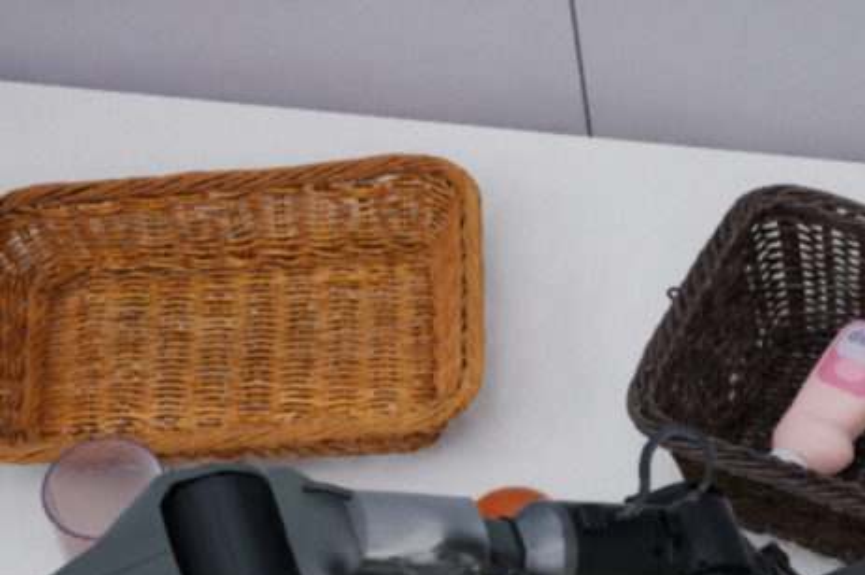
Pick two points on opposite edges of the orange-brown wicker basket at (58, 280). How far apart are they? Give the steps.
True span ≈ 17.6 cm
Edges: (234, 170), (246, 461)
Apparent span = sqrt((246 - 234)^2 + (461 - 170)^2) = 291 px
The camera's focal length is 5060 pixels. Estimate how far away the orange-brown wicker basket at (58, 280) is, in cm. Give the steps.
Distance from the camera = focal length * true span / apparent span = 5060 * 17.6 / 291 = 306.0 cm
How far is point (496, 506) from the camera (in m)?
2.794
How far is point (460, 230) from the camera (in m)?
2.896
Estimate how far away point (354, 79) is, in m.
3.027
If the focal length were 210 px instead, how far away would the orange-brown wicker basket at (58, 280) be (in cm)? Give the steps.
Distance from the camera = focal length * true span / apparent span = 210 * 17.6 / 291 = 12.7 cm
